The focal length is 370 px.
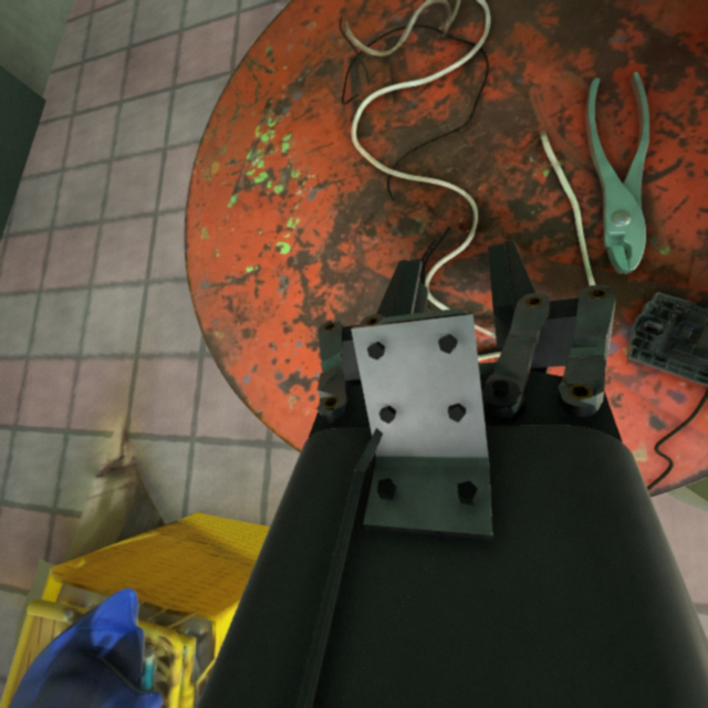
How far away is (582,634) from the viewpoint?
6.1cm

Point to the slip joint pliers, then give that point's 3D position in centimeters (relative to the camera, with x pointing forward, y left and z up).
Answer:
(618, 222), at (32.0, -22.8, 11.3)

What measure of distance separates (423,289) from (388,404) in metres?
0.130

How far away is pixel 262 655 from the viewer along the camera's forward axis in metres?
0.072

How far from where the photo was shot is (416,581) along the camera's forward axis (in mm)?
74

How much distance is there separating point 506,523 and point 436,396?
29 millimetres

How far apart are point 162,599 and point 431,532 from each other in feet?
2.314

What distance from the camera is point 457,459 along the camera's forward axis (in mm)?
87

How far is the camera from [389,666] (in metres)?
0.065

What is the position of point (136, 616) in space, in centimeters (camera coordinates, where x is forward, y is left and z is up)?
(47.5, 27.7, -33.5)

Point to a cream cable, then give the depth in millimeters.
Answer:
(550,154), 357 millimeters

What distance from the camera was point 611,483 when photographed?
0.079 metres

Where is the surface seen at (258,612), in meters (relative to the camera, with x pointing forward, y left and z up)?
(0.079, 0.020, -0.055)

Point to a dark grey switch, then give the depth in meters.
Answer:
[687, 354], 0.285 meters

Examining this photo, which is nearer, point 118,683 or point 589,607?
point 589,607

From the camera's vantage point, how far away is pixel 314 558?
0.084 m

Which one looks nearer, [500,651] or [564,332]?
[500,651]

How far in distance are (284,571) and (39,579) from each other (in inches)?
36.74

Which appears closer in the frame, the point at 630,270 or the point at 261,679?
the point at 261,679

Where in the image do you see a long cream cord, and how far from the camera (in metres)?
(361,107), 0.425 metres

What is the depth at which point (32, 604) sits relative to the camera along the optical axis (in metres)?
0.562
